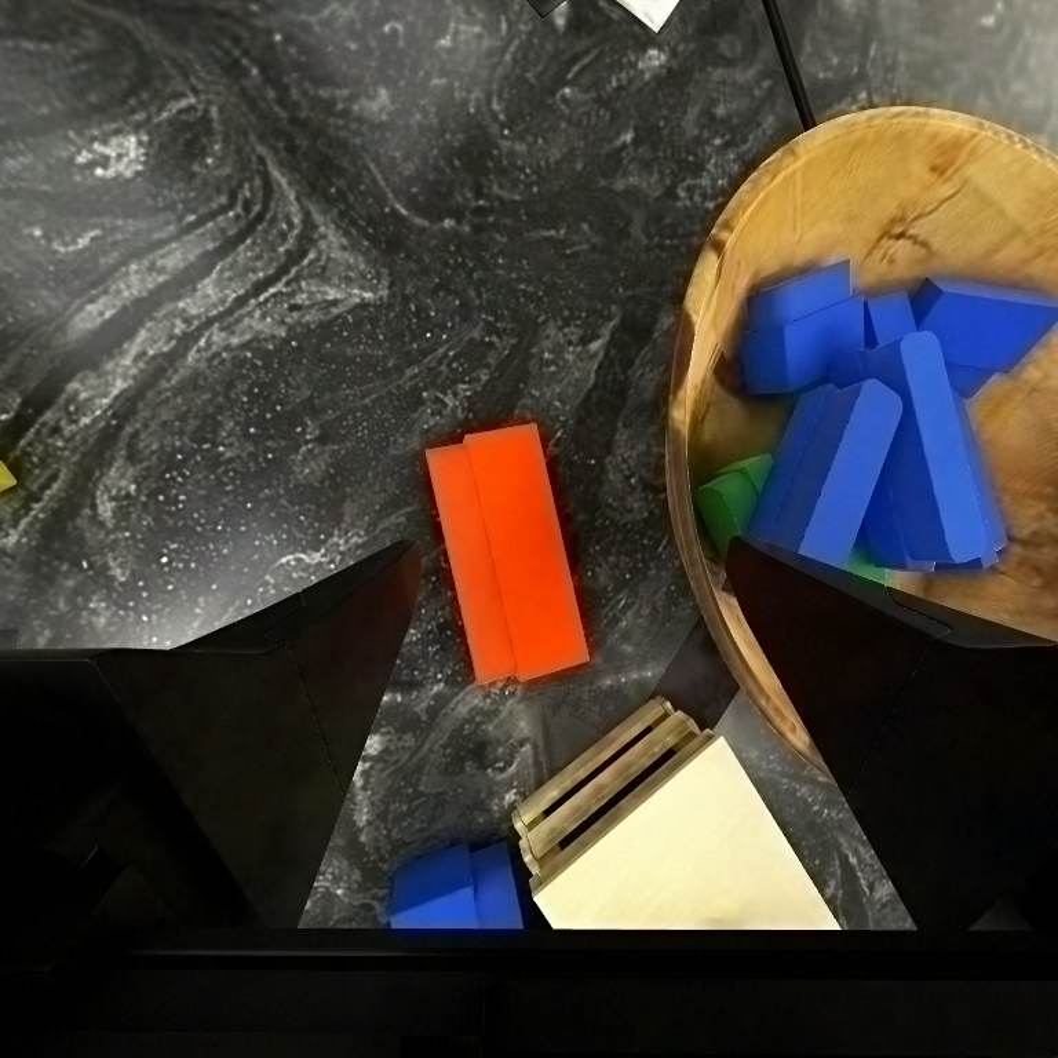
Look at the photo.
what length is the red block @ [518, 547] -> 12.7 centimeters
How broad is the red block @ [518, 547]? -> 5.9 centimeters
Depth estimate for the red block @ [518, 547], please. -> 21.0 centimeters
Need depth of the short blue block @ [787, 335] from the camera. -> 23.6 centimeters
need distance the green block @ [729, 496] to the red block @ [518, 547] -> 12.4 centimeters
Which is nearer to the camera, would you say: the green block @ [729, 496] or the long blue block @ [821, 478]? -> the long blue block
